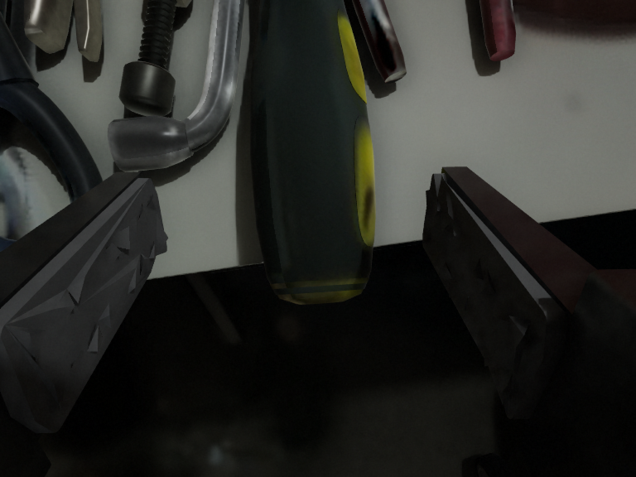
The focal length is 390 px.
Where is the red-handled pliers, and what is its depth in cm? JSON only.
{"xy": [373, 10], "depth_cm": 11.7}
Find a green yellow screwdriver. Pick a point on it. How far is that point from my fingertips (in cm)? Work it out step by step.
Where the fingertips would meet: at (294, 212), depth ≈ 7.2 cm
Green yellow screwdriver: at (299, 184), depth ≈ 8.9 cm
Forward = object depth − fingertip depth = 8.9 − 7.2 = 1.7 cm
Right of the fingertips ≈ 0.0 cm
Down from the fingertips ≈ -0.7 cm
Straight-line distance = √(forward² + right² + down²) = √(1.7² + 0.0² + (-0.7)²) = 1.8 cm
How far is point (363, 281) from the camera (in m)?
0.096
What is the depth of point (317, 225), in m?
0.088
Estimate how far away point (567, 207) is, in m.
0.125
